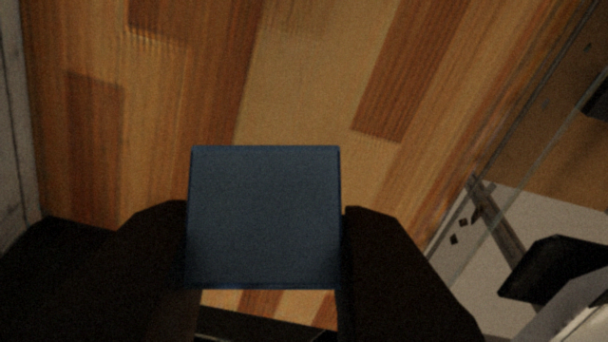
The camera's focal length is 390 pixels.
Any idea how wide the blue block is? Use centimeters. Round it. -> 3
